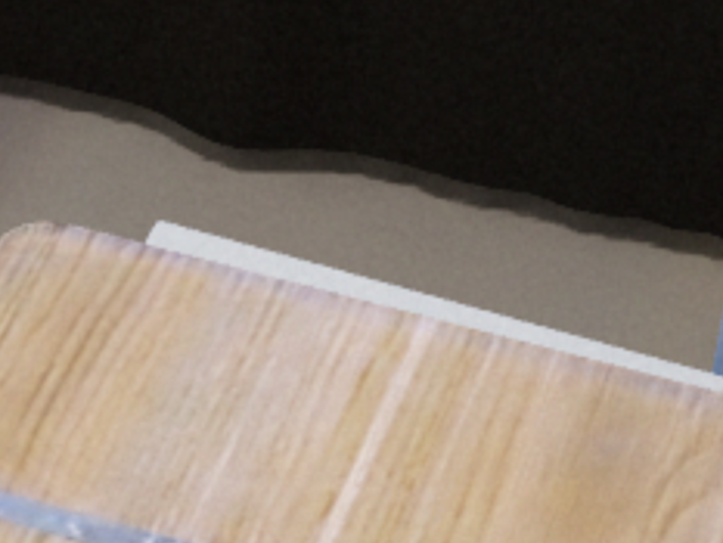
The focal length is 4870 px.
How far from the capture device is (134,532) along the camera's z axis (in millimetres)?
2305

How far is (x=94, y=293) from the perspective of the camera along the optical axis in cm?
244.2

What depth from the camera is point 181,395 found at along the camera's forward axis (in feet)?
7.831

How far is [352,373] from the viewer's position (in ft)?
7.916

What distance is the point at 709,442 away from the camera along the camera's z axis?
2.399 m

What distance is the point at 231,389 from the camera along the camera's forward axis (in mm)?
2394

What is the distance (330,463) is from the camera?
7.736ft

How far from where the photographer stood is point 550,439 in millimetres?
2389

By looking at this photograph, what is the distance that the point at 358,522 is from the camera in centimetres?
232.6
